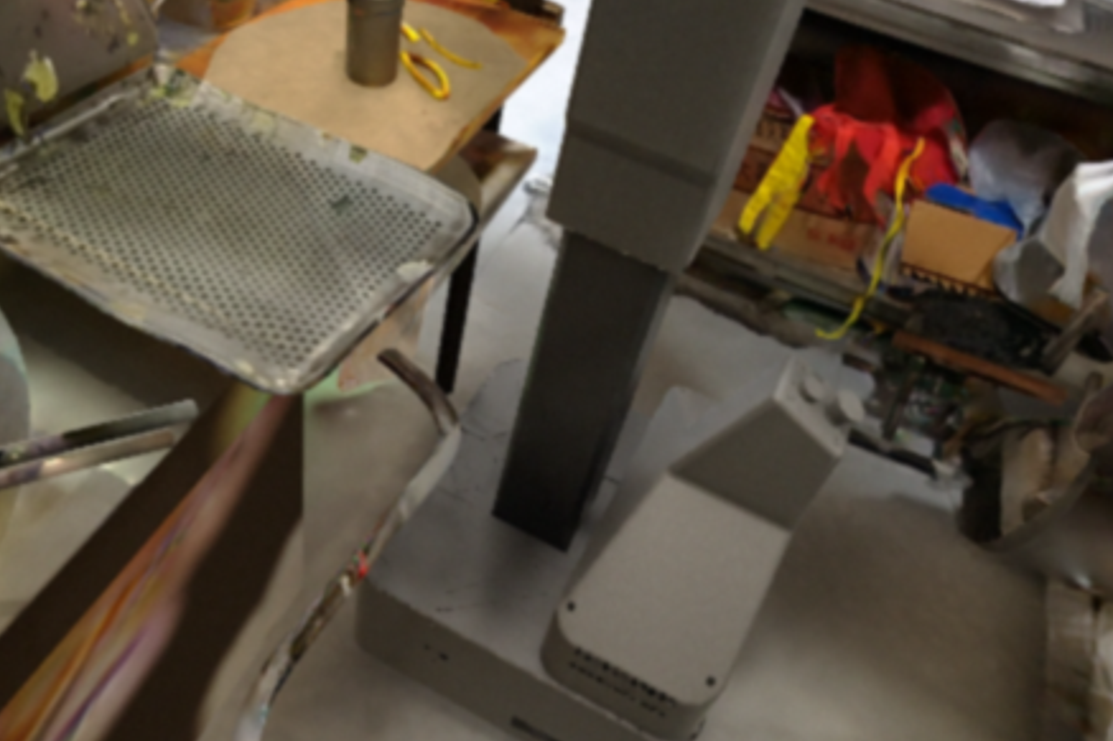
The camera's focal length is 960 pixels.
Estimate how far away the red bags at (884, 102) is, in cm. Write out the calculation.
Physical size ≈ 29.8 cm
Opposite edges: (878, 46), (896, 199)
Size in pixels = √((896 - 878)² + (199 - 46)²) = 154 px
Distance = focal length · physical size / size in pixels = 960 · 29.8 / 154 = 185.8 cm
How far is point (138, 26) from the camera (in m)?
0.958
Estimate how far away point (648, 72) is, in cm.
83.2
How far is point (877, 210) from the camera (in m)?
1.877
